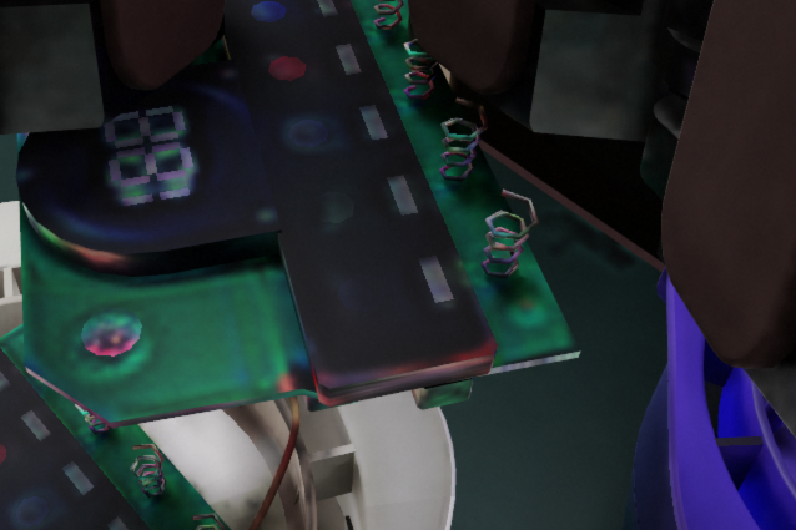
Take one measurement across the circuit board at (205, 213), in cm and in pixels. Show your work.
True span ≈ 6.7 cm
Endpoints: (20, 244), (490, 167)
Span in the image = √((490 - 20)² + (244 - 167)²) = 476 px
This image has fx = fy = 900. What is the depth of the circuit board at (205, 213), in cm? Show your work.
Distance = focal length · true span / span in the image = 900 · 6.7 / 476 = 12.7 cm
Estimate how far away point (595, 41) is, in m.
0.104
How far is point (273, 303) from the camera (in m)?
0.115
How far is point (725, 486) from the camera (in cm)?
16.5
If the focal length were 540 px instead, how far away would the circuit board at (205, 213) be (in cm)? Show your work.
Distance = focal length · true span / span in the image = 540 · 6.7 / 476 = 7.6 cm
